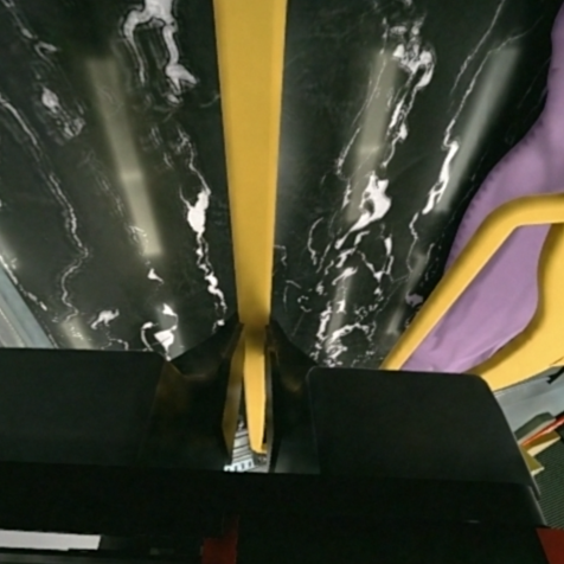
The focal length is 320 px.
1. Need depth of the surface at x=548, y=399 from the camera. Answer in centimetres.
About 80 cm.
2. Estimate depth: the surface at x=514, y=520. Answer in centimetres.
It's 3 cm away.
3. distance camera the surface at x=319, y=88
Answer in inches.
It's roughly 7 in from the lens.
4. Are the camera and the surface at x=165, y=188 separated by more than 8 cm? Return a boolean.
true
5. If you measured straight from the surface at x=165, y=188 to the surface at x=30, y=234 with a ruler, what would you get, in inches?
Straight line: 3 in.
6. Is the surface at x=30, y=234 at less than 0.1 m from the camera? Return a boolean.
false
